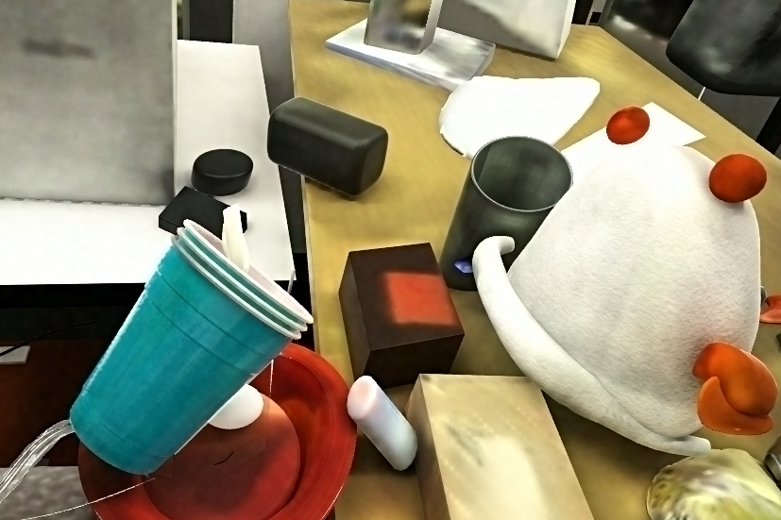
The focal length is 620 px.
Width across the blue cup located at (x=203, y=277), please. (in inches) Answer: ~3.0 inches
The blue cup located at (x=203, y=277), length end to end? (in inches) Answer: ~5.5 inches
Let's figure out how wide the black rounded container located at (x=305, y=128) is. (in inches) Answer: ~3.3 inches
